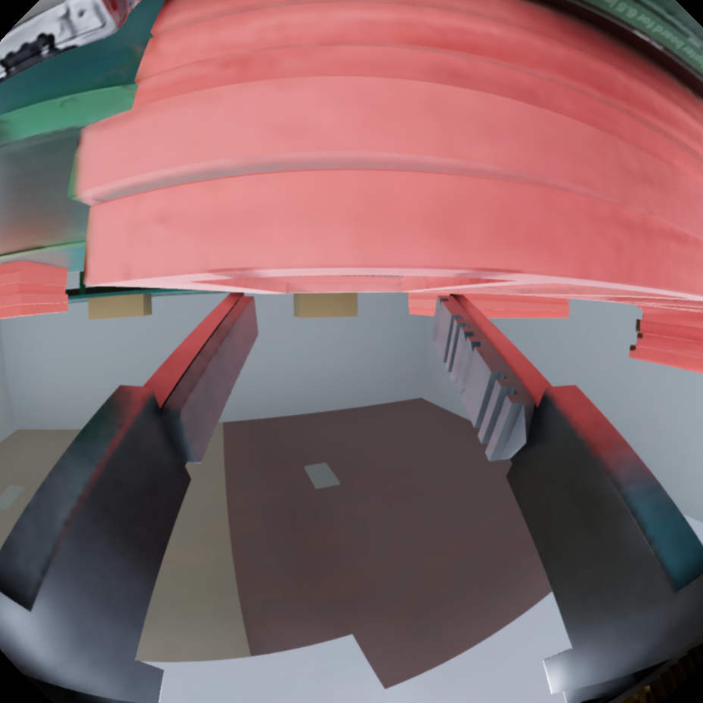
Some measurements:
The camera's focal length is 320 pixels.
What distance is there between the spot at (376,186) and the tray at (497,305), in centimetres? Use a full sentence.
The distance from the spot at (376,186) to the tray at (497,305) is 71.7 cm.
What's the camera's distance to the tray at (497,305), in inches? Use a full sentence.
In this image, the depth of the tray at (497,305) is roughly 27.1 in.
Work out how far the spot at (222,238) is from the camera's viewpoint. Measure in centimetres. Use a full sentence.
The camera is separated from the spot at (222,238) by 5.7 cm.
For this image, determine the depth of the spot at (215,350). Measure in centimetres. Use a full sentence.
The range from the camera to the spot at (215,350) is 5.3 cm.
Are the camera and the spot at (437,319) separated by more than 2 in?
yes
